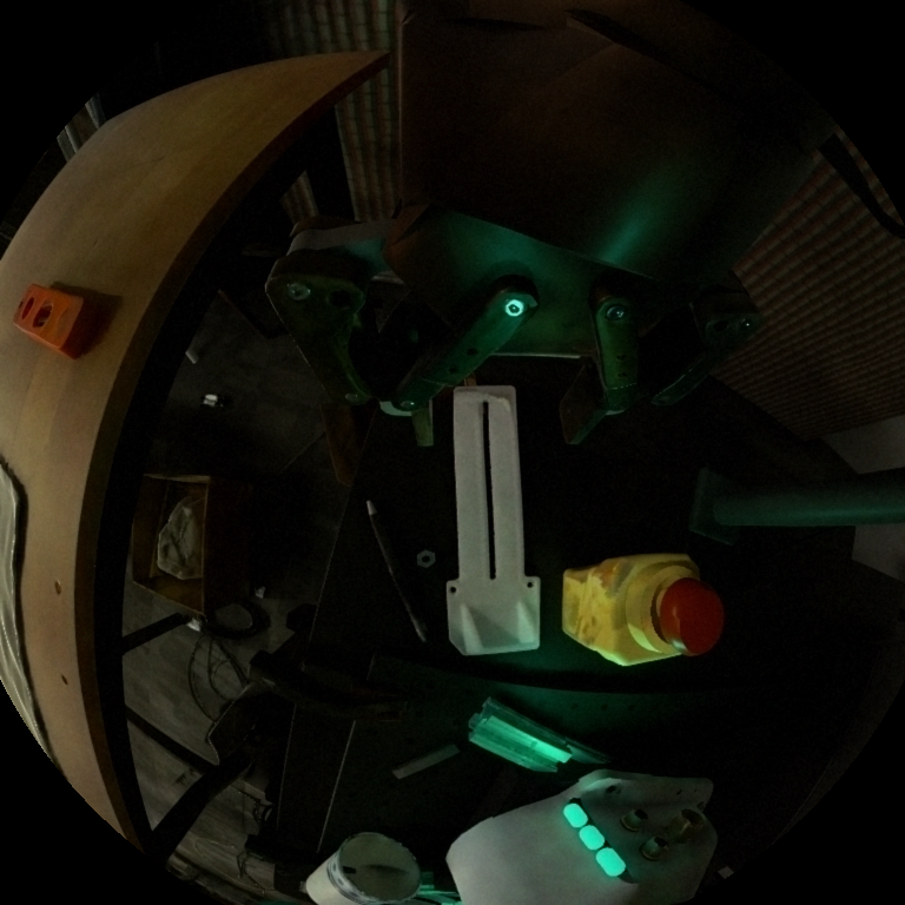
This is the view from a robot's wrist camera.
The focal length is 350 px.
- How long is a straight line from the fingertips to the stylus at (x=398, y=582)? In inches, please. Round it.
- 4in
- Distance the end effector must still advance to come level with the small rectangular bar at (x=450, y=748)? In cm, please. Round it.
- 8cm
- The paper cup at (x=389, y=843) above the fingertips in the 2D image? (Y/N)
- N
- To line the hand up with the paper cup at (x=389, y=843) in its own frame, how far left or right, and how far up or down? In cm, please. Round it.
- left: 7cm, then down: 31cm
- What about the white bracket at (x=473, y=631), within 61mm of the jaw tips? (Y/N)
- N
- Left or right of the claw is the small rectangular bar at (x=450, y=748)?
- left
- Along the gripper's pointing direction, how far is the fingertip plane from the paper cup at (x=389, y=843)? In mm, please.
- 109mm
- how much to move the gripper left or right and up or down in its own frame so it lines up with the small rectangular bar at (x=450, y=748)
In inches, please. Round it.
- left: 1in, then down: 7in
